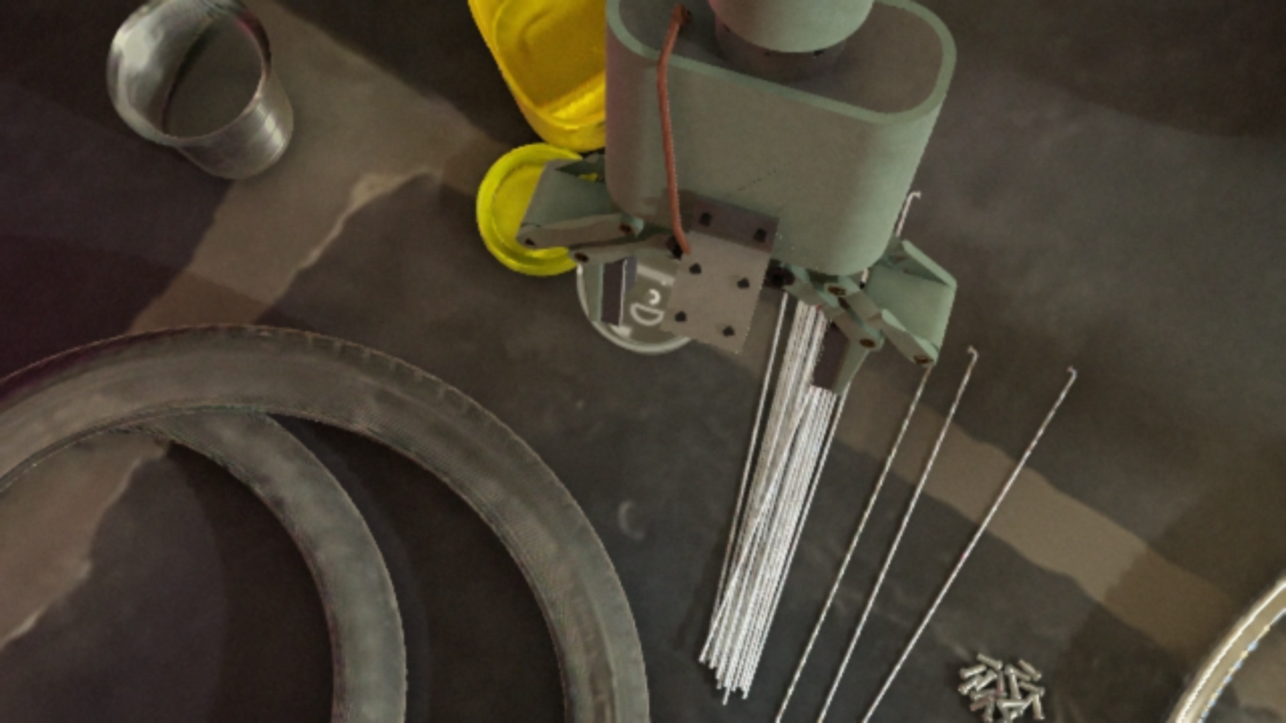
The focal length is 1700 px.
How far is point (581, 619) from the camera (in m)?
0.875
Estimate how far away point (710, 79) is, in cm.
47.6
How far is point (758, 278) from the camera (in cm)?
54.2
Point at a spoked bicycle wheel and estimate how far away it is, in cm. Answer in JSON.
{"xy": [1214, 685], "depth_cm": 87.6}
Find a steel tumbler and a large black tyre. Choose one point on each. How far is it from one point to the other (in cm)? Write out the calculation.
Steel tumbler: at (185, 93), depth ≈ 98.0 cm
Large black tyre: at (549, 563), depth ≈ 87.8 cm
Difference across the image ≈ 33.6 cm
Depth difference = 98.0 - 87.8 = 10.2 cm
Distance = sqrt(difference across the image^2 + depth difference^2) = sqrt(33.6^2 + 10.2^2) = 35.1 cm
